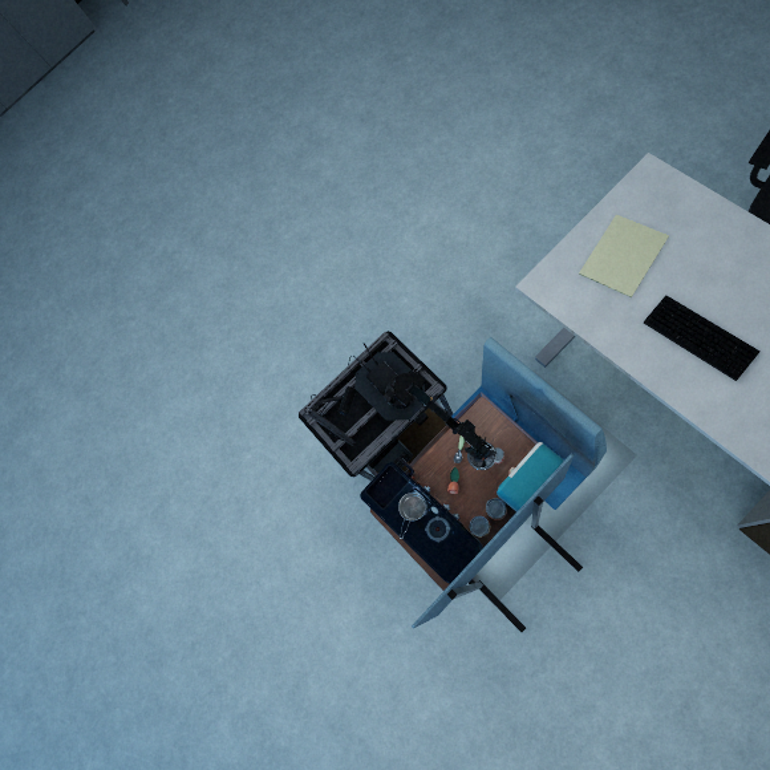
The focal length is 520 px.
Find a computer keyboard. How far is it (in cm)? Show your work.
Pixel: (725, 347)
Edge pixels: (653, 309), (748, 366)
Size in the image = √((748 - 653)² + (366 - 309)²) = 111 px
True size ≈ 35.8 cm
Depth = focal length × true size / size in the image = 520 × 35.8 / 111 = 167.7 cm
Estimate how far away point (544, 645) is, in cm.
230.6
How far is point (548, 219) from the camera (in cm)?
285.1
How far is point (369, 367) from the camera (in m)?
2.00
